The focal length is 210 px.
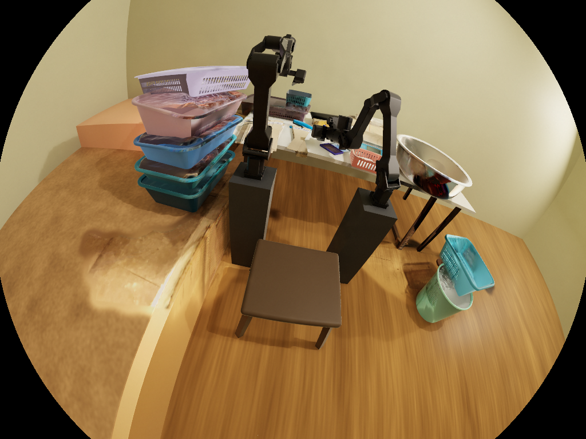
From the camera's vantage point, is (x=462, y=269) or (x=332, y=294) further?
(x=462, y=269)

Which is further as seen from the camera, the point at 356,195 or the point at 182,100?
the point at 356,195

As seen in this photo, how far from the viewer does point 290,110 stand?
1.043 m

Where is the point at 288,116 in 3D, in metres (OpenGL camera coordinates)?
(-0.025, 0.598, -1.089)

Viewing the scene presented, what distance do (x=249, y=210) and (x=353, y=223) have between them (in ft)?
1.265

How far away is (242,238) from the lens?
0.825 metres

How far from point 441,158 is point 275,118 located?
3.562 ft

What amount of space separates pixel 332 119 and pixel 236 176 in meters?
0.495

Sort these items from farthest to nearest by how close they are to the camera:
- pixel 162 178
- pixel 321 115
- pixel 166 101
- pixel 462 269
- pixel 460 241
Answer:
pixel 321 115 → pixel 460 241 → pixel 462 269 → pixel 162 178 → pixel 166 101

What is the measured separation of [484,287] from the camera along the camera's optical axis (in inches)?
25.76

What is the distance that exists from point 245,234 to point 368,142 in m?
0.755

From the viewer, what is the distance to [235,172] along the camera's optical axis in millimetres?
676

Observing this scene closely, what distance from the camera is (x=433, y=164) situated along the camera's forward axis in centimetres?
110.0

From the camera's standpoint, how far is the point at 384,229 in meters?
0.721

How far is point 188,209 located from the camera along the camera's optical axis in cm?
75.3

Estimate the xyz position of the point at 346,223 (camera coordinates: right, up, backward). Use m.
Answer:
(0.221, -0.015, -0.829)

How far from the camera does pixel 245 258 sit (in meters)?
0.921
